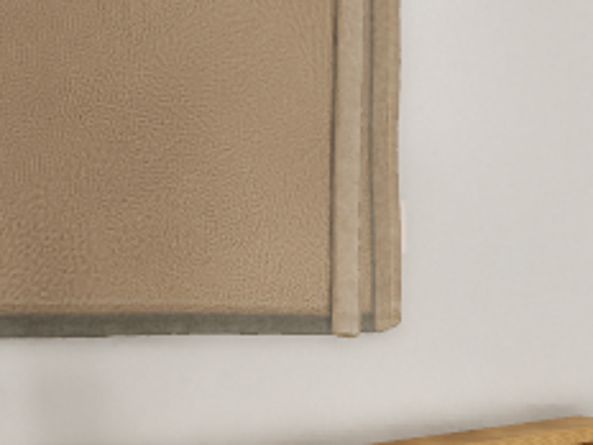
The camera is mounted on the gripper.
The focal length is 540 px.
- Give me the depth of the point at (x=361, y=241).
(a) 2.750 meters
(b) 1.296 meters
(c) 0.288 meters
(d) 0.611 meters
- c
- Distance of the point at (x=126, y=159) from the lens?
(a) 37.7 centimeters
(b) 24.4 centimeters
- b
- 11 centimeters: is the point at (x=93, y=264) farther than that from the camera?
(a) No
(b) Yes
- b
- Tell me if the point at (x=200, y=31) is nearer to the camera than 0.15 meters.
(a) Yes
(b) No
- b
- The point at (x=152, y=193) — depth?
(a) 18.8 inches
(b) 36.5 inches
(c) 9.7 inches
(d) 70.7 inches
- c
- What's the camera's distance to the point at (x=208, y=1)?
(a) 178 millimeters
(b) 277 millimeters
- b
